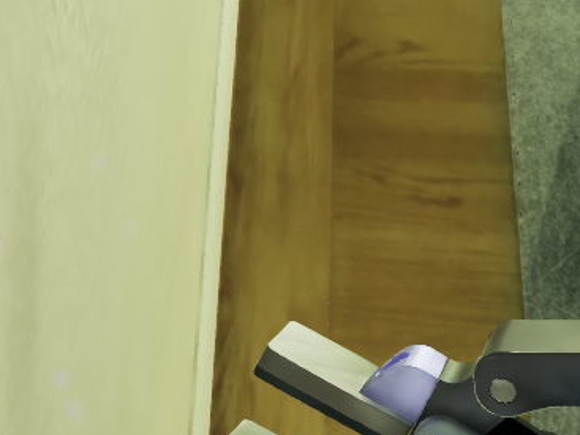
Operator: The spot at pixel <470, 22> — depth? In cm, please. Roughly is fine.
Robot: about 178 cm
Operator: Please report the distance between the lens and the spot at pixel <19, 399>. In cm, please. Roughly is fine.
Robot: about 52 cm
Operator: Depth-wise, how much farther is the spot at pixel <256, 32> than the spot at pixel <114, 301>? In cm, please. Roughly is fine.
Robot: about 99 cm
